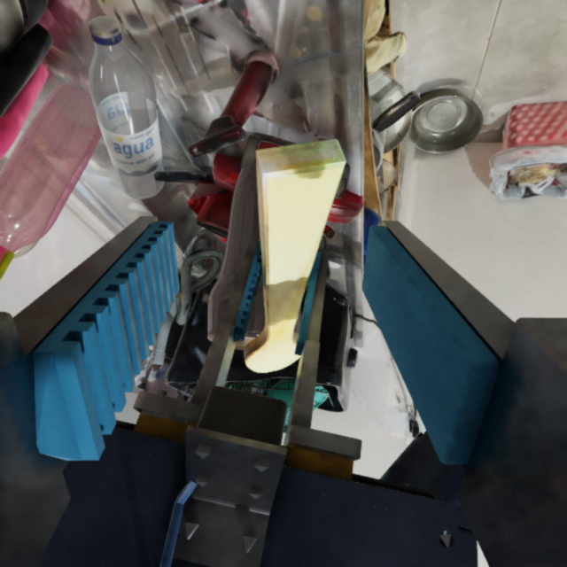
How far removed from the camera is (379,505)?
0.416 ft

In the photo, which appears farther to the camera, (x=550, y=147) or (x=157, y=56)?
(x=550, y=147)

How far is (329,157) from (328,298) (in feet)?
2.65

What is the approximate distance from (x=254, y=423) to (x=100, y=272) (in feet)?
0.22

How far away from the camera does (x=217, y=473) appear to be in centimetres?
11.3

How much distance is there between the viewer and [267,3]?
0.37 m

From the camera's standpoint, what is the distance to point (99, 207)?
776 mm

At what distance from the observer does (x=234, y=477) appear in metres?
0.11

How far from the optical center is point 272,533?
12.1 centimetres

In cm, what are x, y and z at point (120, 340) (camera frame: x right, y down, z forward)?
(-2.3, 0.8, 5.4)

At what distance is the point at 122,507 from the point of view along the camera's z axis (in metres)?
0.12

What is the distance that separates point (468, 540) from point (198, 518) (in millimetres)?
85

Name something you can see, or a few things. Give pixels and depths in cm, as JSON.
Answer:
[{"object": "grey looped tube", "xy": [183, 299], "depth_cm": 90.0}, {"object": "red polka-dot container", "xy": [533, 130], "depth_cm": 128.2}]

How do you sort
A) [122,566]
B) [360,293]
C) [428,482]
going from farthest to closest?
1. [360,293]
2. [428,482]
3. [122,566]

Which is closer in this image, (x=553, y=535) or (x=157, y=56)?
(x=553, y=535)

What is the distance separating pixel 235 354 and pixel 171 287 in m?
0.83

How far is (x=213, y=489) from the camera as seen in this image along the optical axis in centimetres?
11.9

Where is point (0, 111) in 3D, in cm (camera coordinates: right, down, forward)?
(-25.9, -15.8, 35.7)
